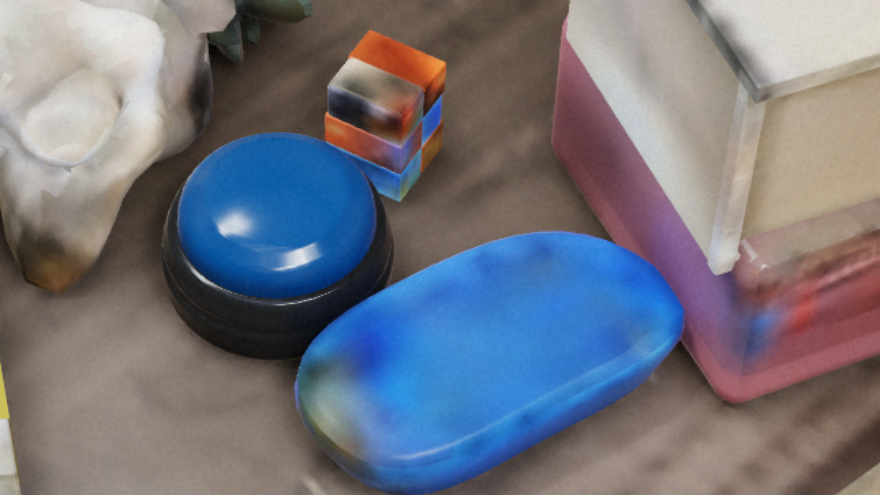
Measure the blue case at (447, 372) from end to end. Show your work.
Actual span ≈ 14.8 cm
Edges: (316, 443), (650, 264)
Apparent span = √((650 − 316)² + (443 − 264)²) = 379 px
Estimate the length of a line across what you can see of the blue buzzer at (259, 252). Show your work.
Actual span ≈ 8.9 cm
Edges: (180, 317), (361, 170)
Apparent span = √((361 − 180)² + (317 − 170)²) = 233 px
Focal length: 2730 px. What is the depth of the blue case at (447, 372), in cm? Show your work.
Distance from the camera = focal length × actual span / apparent span = 2730 × 14.8 / 379 = 106.6 cm
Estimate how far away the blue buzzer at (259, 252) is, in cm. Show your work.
Distance from the camera = focal length × actual span / apparent span = 2730 × 8.9 / 233 = 104.3 cm
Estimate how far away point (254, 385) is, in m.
1.034
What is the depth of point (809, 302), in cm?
98.5
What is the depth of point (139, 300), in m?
1.057
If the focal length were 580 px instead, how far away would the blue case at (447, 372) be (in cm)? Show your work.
Distance from the camera = focal length × actual span / apparent span = 580 × 14.8 / 379 = 22.6 cm
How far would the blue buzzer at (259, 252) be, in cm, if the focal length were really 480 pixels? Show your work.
Distance from the camera = focal length × actual span / apparent span = 480 × 8.9 / 233 = 18.3 cm
